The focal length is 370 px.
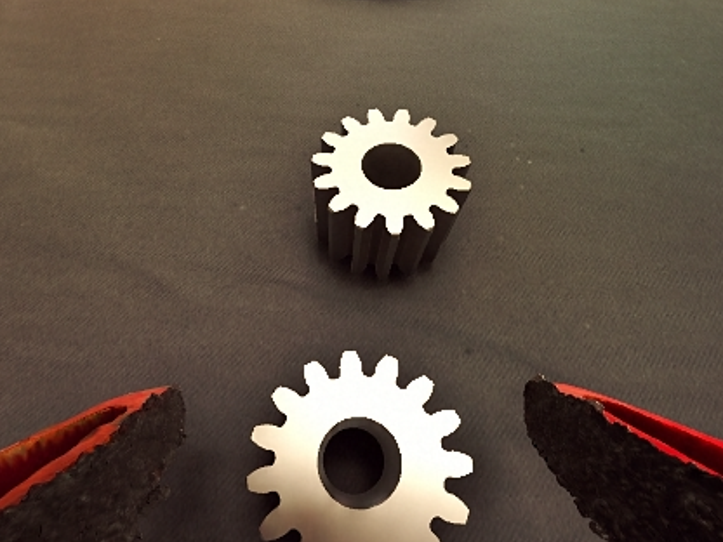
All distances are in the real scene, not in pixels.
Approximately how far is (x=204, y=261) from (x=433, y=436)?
0.270ft

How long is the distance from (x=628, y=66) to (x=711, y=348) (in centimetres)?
11.7

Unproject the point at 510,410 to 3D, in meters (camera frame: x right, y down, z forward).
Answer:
(0.038, 0.037, 0.098)

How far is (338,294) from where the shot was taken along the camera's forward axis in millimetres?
110

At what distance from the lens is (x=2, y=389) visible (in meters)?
0.090

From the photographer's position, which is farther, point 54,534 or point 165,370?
point 165,370

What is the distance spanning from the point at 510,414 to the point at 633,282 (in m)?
0.058

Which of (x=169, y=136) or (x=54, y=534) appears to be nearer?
(x=54, y=534)

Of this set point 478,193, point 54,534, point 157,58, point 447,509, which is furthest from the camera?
point 157,58

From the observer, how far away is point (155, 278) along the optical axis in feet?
0.354

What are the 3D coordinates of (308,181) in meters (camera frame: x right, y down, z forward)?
(-0.019, -0.030, 0.128)

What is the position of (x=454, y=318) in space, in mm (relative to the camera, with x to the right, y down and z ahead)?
(26, 14, 109)

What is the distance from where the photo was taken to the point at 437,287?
0.113 m

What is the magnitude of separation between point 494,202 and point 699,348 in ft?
0.228

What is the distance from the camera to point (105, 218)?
11.6 cm

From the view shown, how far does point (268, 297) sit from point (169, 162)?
6.4 cm

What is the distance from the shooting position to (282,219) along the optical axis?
0.395ft

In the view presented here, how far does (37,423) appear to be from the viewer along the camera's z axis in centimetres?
8.7

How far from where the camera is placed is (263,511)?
0.083 m

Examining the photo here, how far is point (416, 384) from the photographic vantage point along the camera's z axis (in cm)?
7.4

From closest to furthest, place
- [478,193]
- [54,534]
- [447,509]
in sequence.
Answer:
[54,534]
[447,509]
[478,193]

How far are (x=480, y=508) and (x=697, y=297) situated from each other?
0.090 meters

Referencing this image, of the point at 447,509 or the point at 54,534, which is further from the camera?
the point at 447,509
